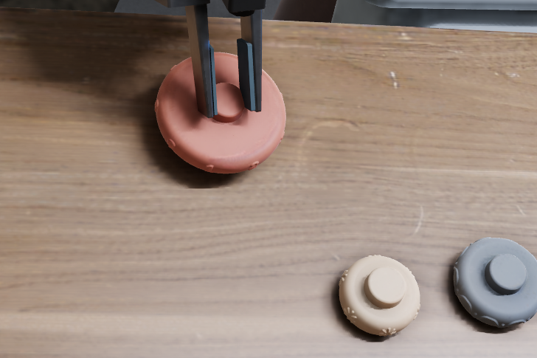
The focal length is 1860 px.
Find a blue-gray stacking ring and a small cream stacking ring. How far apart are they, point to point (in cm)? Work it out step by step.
Blue-gray stacking ring: pixel (499, 294), depth: about 115.7 cm
Small cream stacking ring: pixel (382, 311), depth: about 113.8 cm
Gap in the image plane: about 7.5 cm
Depth gap = 115.7 - 113.8 = 1.9 cm
Distance = sqrt(gap in the image plane^2 + depth gap^2) = sqrt(7.5^2 + 1.9^2) = 7.7 cm
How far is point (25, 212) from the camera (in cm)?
114.8
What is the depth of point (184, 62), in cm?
118.7
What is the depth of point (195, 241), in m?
1.16
